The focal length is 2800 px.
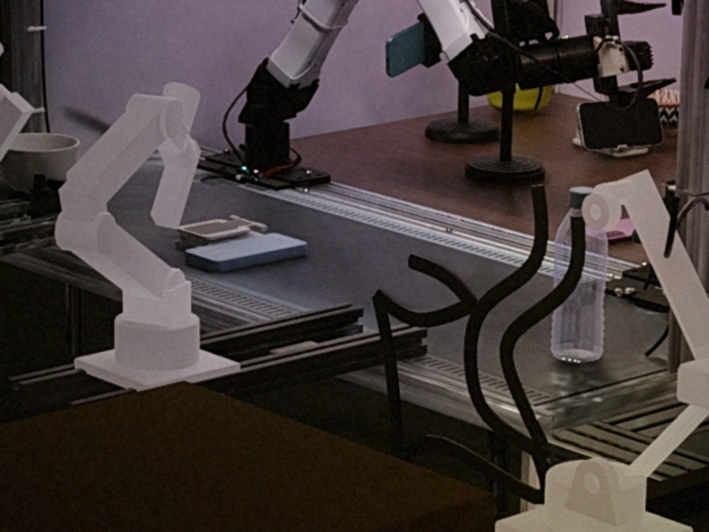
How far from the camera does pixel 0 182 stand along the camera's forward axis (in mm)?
3836

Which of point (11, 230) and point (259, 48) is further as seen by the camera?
point (259, 48)

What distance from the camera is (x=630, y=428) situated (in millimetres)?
2842

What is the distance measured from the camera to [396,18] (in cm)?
434.4

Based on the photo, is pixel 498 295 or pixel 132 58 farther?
pixel 132 58

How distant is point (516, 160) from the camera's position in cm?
393.9

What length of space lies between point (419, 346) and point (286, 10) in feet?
4.01

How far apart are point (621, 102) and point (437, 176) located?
38.3cm

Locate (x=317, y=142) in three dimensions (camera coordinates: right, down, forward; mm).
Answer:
(-55, -181, 4128)

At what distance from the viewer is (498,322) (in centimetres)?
320.7

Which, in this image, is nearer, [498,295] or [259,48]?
[498,295]

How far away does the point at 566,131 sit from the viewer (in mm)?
4234

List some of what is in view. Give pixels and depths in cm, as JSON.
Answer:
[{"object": "blue phone", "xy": [402, 48], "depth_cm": 417.7}, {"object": "white folding phone stand", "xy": [621, 149], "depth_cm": 404.8}, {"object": "power bank", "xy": [275, 246], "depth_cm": 346.2}, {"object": "black stand", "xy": [511, 169], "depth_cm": 389.3}]

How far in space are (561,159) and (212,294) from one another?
0.90m

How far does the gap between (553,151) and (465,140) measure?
0.13 meters

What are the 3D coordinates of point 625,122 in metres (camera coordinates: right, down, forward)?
(0.393, -0.208, 4.065)

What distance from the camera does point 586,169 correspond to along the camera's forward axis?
13.091ft

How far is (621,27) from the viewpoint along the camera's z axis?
445.4cm
